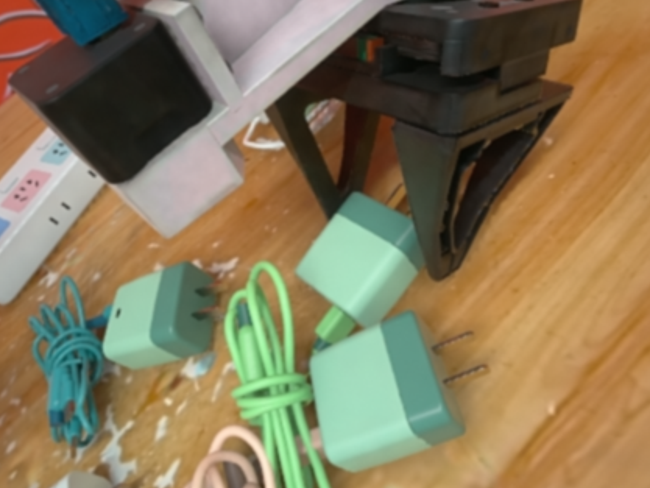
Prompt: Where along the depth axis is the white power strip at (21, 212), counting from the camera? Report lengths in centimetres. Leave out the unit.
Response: 34.7

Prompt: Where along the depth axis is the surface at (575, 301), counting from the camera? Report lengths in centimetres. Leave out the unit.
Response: 18.4

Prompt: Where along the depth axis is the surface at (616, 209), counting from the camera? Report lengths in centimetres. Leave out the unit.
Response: 19.5

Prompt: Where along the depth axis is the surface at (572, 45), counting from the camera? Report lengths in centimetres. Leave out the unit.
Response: 25.0

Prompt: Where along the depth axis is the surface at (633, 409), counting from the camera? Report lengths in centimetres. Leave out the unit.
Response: 16.0

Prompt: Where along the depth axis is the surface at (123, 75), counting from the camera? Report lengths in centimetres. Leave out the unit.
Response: 10.3

